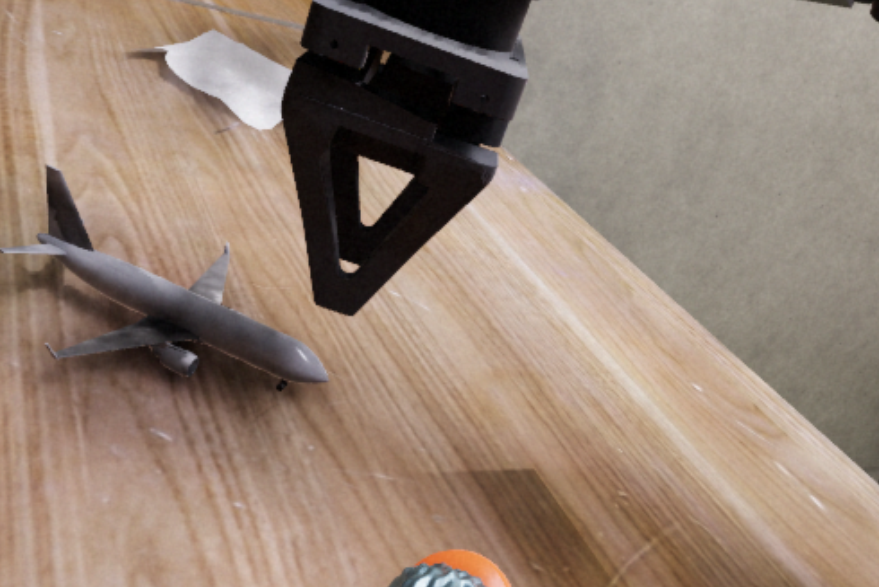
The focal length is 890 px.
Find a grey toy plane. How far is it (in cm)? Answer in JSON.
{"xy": [182, 315], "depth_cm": 36.4}
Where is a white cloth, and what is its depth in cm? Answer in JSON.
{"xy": [232, 78], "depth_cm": 72.8}
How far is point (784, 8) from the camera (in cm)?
157.6
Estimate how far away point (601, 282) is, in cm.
60.2
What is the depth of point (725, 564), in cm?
36.4
